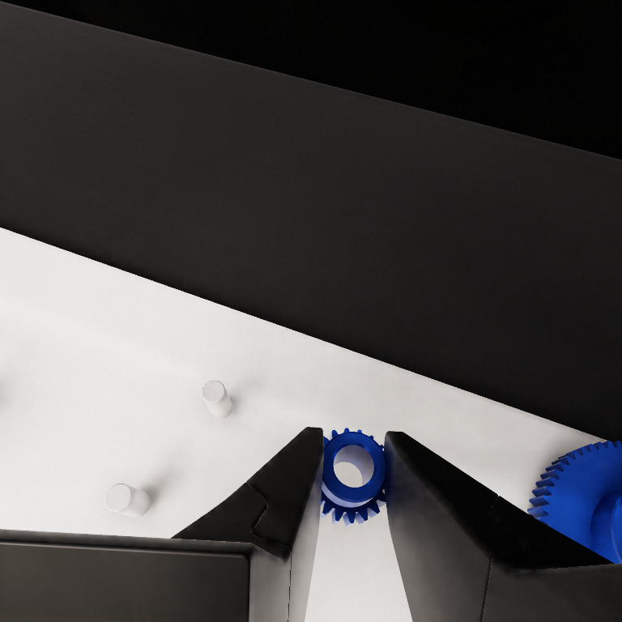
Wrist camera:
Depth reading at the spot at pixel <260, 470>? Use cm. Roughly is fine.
8 centimeters

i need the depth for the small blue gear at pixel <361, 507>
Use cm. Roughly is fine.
11 centimeters

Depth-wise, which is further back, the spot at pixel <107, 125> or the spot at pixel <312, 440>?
the spot at pixel <107, 125>

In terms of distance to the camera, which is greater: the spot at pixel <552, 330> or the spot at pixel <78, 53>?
the spot at pixel <78, 53>

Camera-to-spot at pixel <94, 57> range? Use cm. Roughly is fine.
27 centimeters

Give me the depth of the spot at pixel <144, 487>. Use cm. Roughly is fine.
15 centimeters

